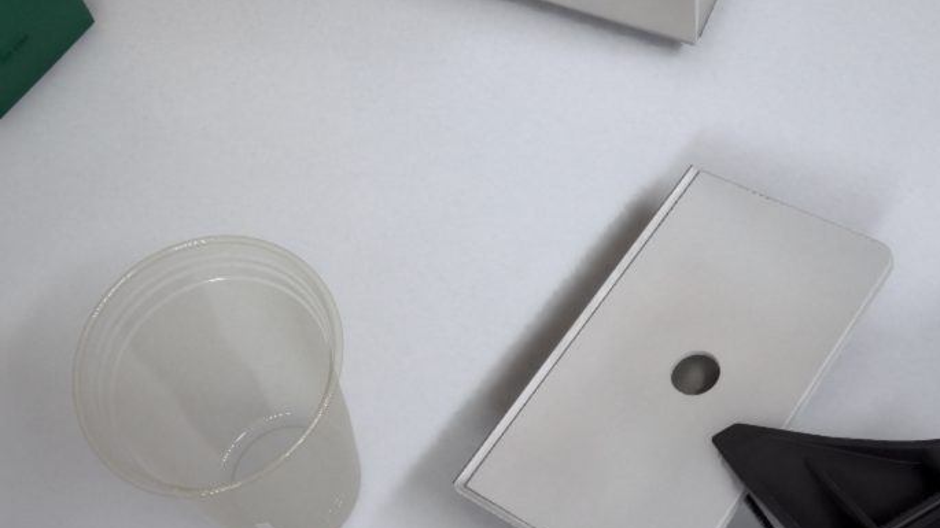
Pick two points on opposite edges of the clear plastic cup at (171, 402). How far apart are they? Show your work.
True span: about 9.2 cm
Endpoints: (76, 415), (338, 381)
Span in pixels = sqrt((338 - 76)^2 + (415 - 381)^2) = 264 px
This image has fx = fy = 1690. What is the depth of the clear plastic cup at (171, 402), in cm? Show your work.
Distance from the camera = focal length * true span / span in pixels = 1690 * 9.2 / 264 = 58.9 cm
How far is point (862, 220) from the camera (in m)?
0.749
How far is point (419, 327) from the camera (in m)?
0.742
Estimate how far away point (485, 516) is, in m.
0.699
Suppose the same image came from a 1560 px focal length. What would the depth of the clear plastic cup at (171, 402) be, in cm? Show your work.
Distance from the camera = focal length * true span / span in pixels = 1560 * 9.2 / 264 = 54.4 cm
